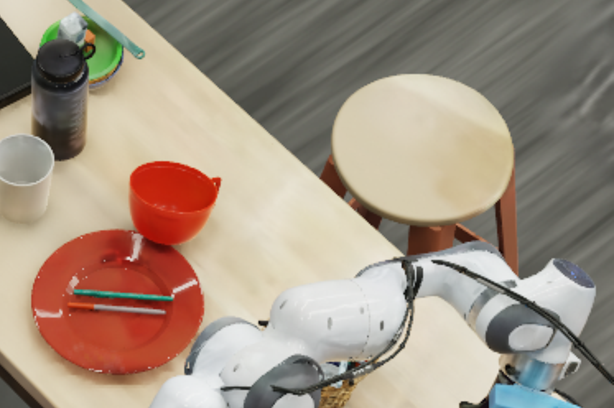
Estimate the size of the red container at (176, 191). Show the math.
True size ≈ 12.9 cm
Edges: (128, 192), (210, 213)
Size in the image = sqrt((210 - 128)^2 + (213 - 192)^2) = 85 px
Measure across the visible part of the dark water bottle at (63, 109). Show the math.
True size ≈ 8.7 cm
Edges: (31, 109), (87, 109)
Size in the image = 87 - 31 = 56 px
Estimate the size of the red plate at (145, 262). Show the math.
True size ≈ 26.5 cm
Edges: (31, 301), (204, 301)
Size in the image = 204 - 31 = 173 px
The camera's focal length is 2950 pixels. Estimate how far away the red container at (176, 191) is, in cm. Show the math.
Distance from the camera = focal length * true size / size in the image = 2950 * 12.9 / 85 = 447.7 cm
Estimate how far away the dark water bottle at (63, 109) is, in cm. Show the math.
Distance from the camera = focal length * true size / size in the image = 2950 * 8.7 / 56 = 458.3 cm
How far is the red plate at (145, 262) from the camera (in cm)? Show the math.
Distance from the camera = focal length * true size / size in the image = 2950 * 26.5 / 173 = 451.9 cm
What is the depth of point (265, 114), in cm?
592.0
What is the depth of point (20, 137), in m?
4.58
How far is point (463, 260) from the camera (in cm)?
410.6
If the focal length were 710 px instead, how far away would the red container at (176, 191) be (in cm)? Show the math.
Distance from the camera = focal length * true size / size in the image = 710 * 12.9 / 85 = 107.8 cm
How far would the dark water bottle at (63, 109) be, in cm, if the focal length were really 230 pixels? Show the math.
Distance from the camera = focal length * true size / size in the image = 230 * 8.7 / 56 = 35.7 cm
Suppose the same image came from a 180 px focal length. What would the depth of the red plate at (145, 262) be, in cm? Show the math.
Distance from the camera = focal length * true size / size in the image = 180 * 26.5 / 173 = 27.6 cm
